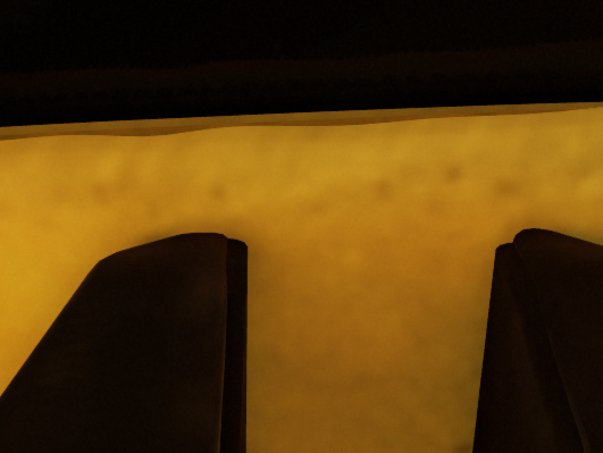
How far away does pixel [14, 236] sit from the point where this was shot?
A: 0.10 m
B: 0.05 m
C: 0.02 m
Answer: A
Give me the range from the camera to pixel [85, 158].
A: 0.06 m
B: 0.03 m
C: 0.16 m
D: 0.09 m
Answer: D
Depth reading at pixel [383, 340]?
A: 0.10 m
B: 0.06 m
Answer: A
How far away does pixel [170, 361] sit from the point where this was shot?
A: 0.08 m
B: 0.14 m
Answer: A
Estimate the real-world distance between pixel [383, 340] and pixel [170, 361].
A: 0.12 m
B: 0.03 m
C: 0.06 m
Answer: B
Give the depth of pixel [563, 122] relative to the camera.
A: 0.37 m
B: 0.09 m
C: 0.19 m
D: 0.05 m
Answer: B
does the camera sit more than 0.06 m from pixel [317, 115]
A: No
B: Yes
Answer: B
